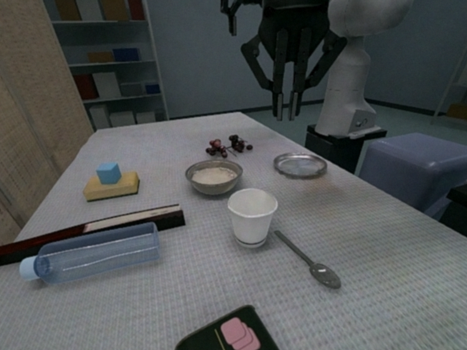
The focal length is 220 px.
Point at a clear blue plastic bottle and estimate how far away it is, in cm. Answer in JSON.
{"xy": [69, 266], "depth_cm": 29.2}
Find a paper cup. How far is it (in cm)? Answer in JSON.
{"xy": [259, 211], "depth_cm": 37.9}
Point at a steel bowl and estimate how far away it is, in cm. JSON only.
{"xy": [207, 165], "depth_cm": 56.0}
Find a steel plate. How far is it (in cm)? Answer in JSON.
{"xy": [302, 165], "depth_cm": 60.2}
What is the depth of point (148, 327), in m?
0.261
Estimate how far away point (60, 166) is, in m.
1.087
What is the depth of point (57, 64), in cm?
113.8
